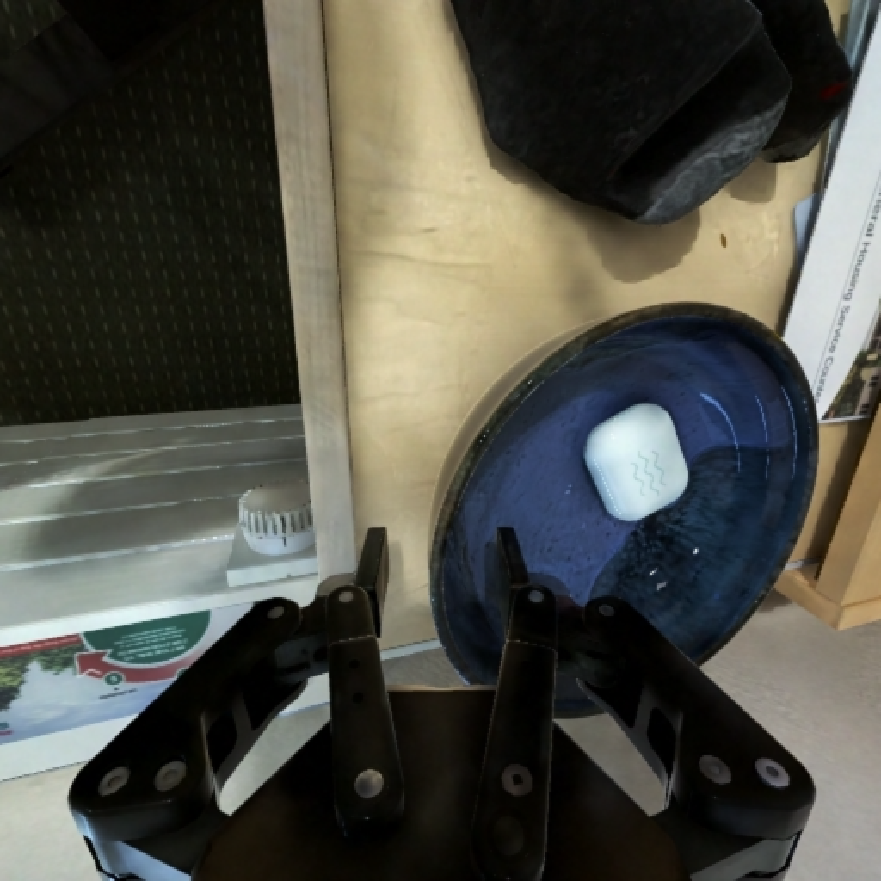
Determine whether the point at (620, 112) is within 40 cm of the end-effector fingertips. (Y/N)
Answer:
Y
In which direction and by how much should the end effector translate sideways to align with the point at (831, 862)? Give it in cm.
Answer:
right by 23.2 cm
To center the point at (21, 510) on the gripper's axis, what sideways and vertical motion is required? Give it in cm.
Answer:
left by 36.5 cm, then down by 9.8 cm
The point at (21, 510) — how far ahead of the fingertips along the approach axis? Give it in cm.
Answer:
20.5 cm
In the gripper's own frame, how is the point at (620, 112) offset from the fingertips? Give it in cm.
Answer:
right by 6.3 cm, then up by 15.1 cm, then forward by 3.6 cm
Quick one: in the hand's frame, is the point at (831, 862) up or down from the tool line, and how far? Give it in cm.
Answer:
down by 23.0 cm
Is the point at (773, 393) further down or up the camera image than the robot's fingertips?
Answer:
up
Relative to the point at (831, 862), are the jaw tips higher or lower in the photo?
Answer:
higher
